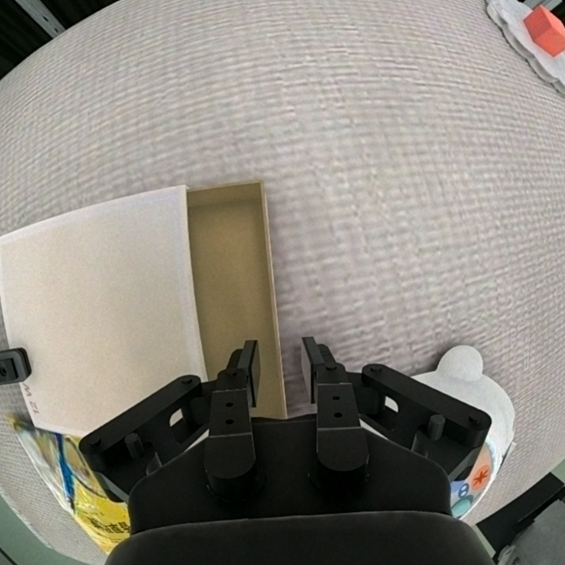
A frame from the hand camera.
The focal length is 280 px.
Give me the direct distance from the point at <100, 496> to the point at <141, 174>. Use cm. Digits only.
Answer: 29.1
In this picture, how far from the camera is the point at <360, 1> (cm)? Digits only.
Answer: 15.8
Estimate how far from the lens the point at <100, 496> is. Use cm. Digits only.
Answer: 16.7
Can you tell me which is farther away, the point at <314, 253> or the point at <149, 318>?
Answer: point at <314, 253>
The point at <141, 174> is how far from the camera (cm)? Digits only.
Answer: 16.8
Which one is farther, camera-wise: the point at <190, 190> or the point at <52, 171>?
Answer: point at <52, 171>
